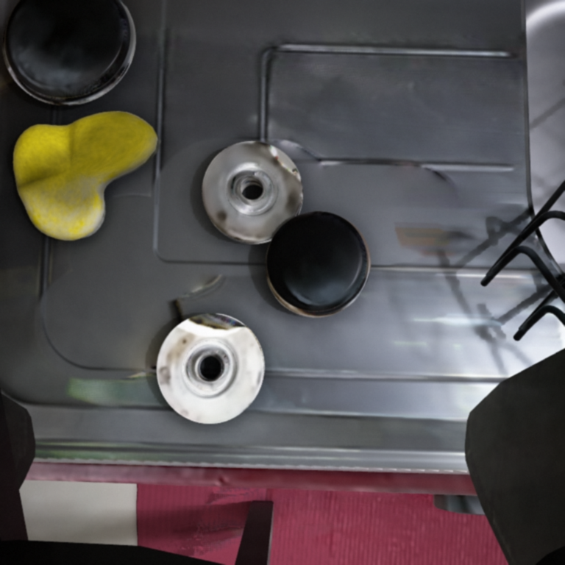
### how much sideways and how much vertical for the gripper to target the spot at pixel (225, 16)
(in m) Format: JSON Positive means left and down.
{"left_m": 0.033, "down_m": -0.075}

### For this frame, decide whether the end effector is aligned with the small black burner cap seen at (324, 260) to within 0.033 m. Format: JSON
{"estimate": false}

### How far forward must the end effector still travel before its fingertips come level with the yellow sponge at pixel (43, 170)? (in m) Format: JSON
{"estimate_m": 0.320}

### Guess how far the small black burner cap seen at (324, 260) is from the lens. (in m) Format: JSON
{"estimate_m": 0.412}

